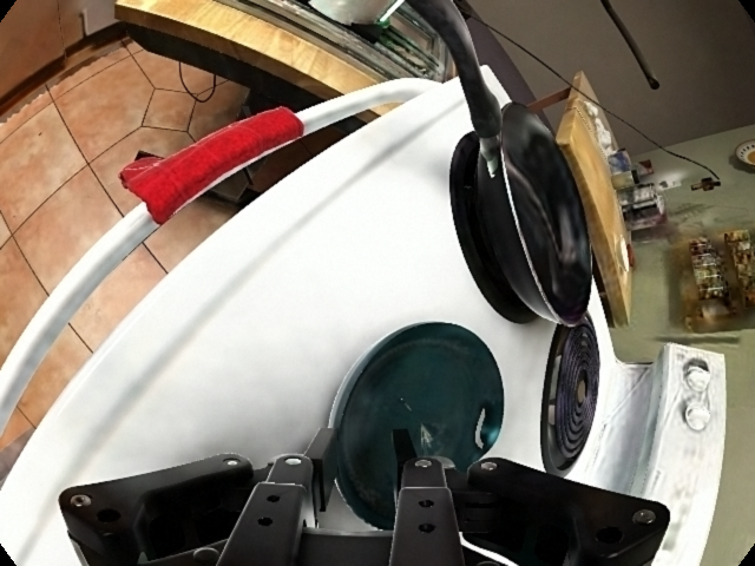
[request] On which side, left or right, of the fingers is the red kitchen towel @ column 244, row 145?
A) left
B) right
[reply] A
[request] On which side, left or right, of the fingers is the black frying pan @ column 512, row 157?
A) right
B) left
[reply] A
[request] On which side, left or right, of the fingers is the point at column 427, row 366?
A) left
B) right
[reply] B
[request] On which side, left or right, of the fingers is the point at column 389, row 157?
A) left
B) right
[reply] B
[request] How far should you strafe to line up with the point at column 374, row 296?
[reply] right: 0.4 centimeters
[request] how far in front of the tool tip is the red kitchen towel @ column 244, row 145, along the approach
A) 6.6 centimeters
B) 1.7 centimeters
C) 2.7 centimeters
D) 4.2 centimeters
[reply] D
[request] Estimate the distance from the camera to the black frying pan @ column 512, row 157.
A) 53.1 centimeters
B) 27.0 centimeters
[reply] B
